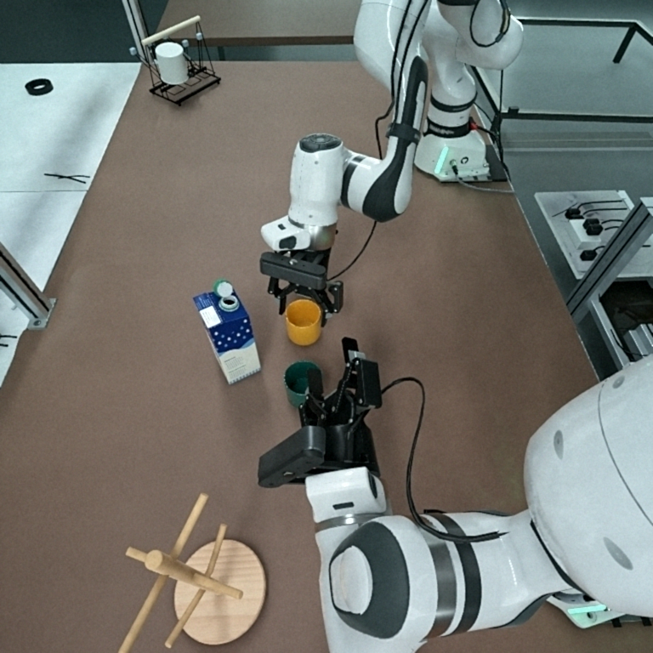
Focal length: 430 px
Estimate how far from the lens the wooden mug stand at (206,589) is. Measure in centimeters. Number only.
57
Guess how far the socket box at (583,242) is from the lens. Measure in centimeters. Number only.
163
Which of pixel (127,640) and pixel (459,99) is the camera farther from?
pixel (459,99)
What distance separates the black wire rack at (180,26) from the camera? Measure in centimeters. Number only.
142
